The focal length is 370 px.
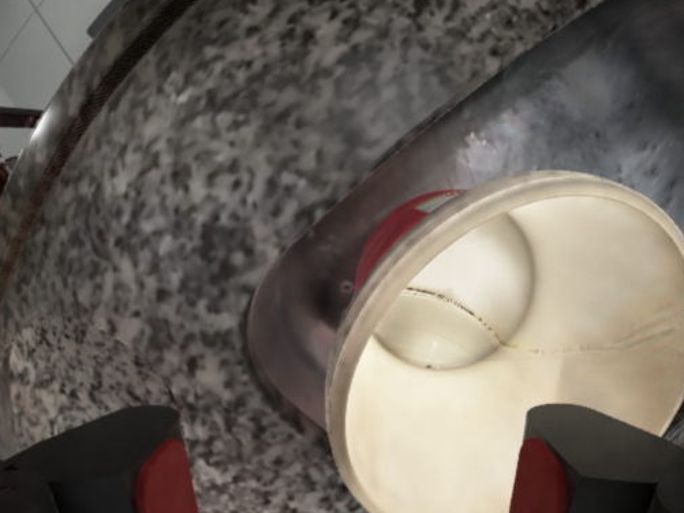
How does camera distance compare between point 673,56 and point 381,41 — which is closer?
point 381,41

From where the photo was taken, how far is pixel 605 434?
0.068 m

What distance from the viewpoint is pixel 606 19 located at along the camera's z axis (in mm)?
223

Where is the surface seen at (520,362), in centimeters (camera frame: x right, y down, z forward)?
(14.4, 8.2, 25.9)

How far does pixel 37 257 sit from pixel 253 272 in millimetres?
129

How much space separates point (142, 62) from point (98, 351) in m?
0.147

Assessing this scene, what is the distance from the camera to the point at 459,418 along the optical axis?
233mm

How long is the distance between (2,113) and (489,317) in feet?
2.754

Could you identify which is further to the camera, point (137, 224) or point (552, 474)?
point (137, 224)

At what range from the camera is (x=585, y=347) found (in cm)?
20.2

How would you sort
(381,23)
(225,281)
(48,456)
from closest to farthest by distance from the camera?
(48,456) < (381,23) < (225,281)

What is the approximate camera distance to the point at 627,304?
0.162 meters

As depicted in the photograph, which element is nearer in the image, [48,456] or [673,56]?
[48,456]

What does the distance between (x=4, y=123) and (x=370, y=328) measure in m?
0.796

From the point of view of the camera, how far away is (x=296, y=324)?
265 millimetres

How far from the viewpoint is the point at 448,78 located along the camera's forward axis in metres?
0.135

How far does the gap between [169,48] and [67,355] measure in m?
0.170

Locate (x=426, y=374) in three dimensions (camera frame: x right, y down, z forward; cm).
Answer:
(7.1, 9.8, 28.8)

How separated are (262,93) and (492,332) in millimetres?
258

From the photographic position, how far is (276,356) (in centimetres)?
20.9

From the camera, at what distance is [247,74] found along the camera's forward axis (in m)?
0.135

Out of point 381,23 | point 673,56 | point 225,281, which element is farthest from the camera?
point 673,56

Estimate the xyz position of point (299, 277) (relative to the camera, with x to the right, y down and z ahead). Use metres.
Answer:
(-0.032, 0.016, 0.274)
